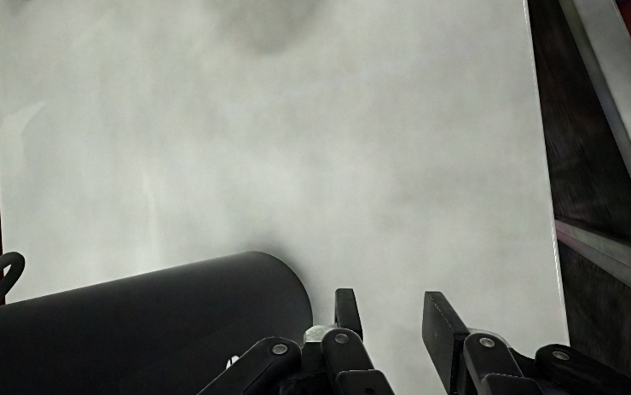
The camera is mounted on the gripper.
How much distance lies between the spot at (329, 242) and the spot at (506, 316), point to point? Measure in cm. I get 10.1 centimetres.
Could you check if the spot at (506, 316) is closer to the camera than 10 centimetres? No.
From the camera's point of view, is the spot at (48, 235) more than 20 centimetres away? Yes.
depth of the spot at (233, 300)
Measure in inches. I'd say 7.1 inches.
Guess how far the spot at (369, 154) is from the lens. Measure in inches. Depth: 8.9 inches.
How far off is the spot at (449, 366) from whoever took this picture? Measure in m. Its depth is about 0.130 metres.
